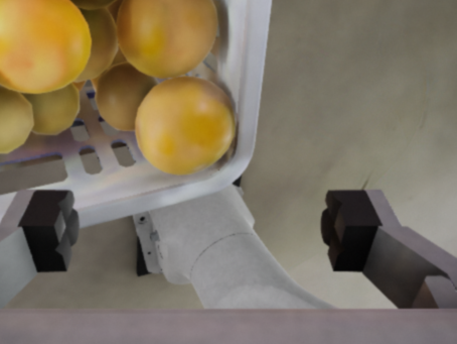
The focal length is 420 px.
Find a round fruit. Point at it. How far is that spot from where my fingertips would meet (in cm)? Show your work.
Where the fingertips would meet: pixel (200, 203), depth ≈ 12.9 cm
Round fruit: pixel (201, 132), depth ≈ 25.5 cm
Ahead = object depth - fingertip depth = 25.5 - 12.9 = 12.6 cm
Right of the fingertips ≈ 0.1 cm
Down from the fingertips ≈ -3.1 cm
Total distance = √(ahead² + right² + down²) = √(12.6² + 0.1² + (-3.1)²) = 13.0 cm
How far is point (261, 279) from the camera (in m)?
0.487
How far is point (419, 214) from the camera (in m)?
1.023
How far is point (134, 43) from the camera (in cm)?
24.2
